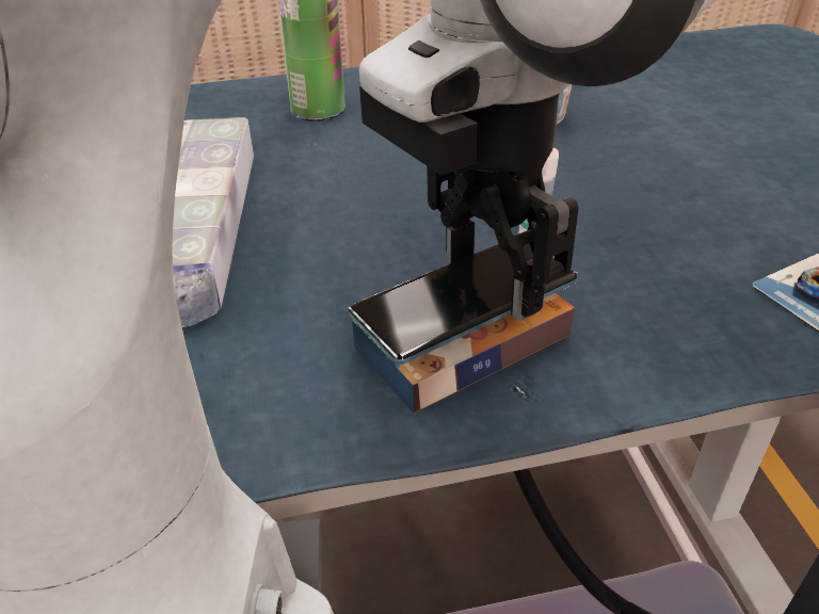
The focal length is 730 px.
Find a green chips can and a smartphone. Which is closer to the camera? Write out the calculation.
Green chips can: pixel (320, 18), depth ≈ 82.4 cm
Smartphone: pixel (396, 318), depth ≈ 52.6 cm
Comparison: 52.6 < 82.4
Answer: smartphone
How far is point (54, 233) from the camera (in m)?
0.220
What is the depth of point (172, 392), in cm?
26.1
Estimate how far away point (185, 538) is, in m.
0.286
